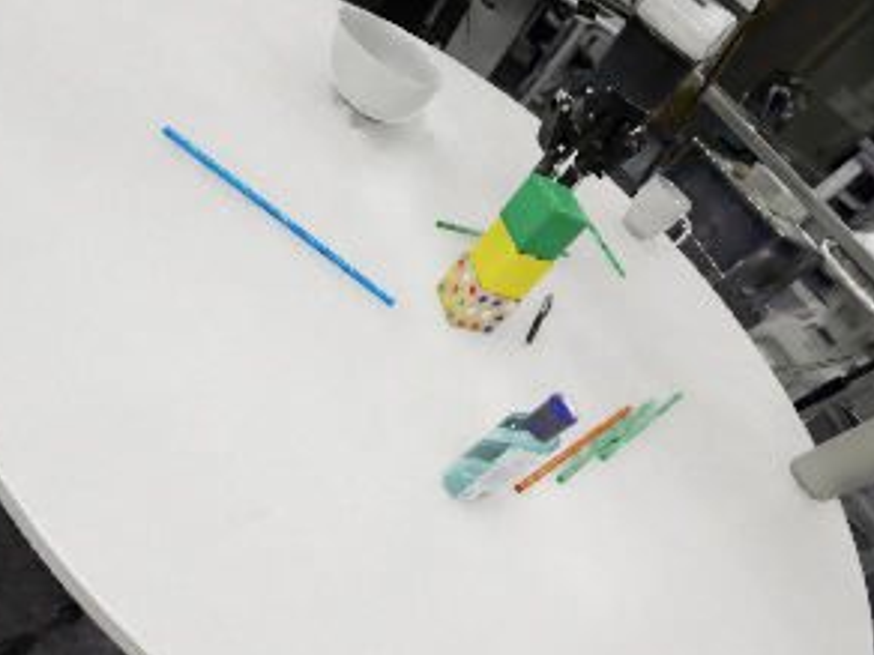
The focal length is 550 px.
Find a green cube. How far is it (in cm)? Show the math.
Position in the image: (549, 204)
Opposite edges: (514, 191), (568, 244)
Apparent size = √((568 − 514)² + (244 − 191)²) = 76 px
Real size ≈ 6.6 cm
Depth = focal length × real size / apparent size = 550 × 6.6 / 76 = 47.8 cm
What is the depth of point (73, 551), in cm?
26.7
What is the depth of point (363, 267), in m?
0.53
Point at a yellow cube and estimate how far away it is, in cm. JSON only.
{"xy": [498, 267], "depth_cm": 50.2}
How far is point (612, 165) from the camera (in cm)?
58.6
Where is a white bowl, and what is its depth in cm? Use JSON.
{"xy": [390, 79], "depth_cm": 64.2}
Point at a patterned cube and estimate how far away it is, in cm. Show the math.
Position in the image: (465, 306)
Opposite edges: (445, 275), (498, 325)
Apparent size = √((498 − 445)² + (325 − 275)²) = 73 px
Real size ≈ 7.4 cm
Depth = focal length × real size / apparent size = 550 × 7.4 / 73 = 55.8 cm
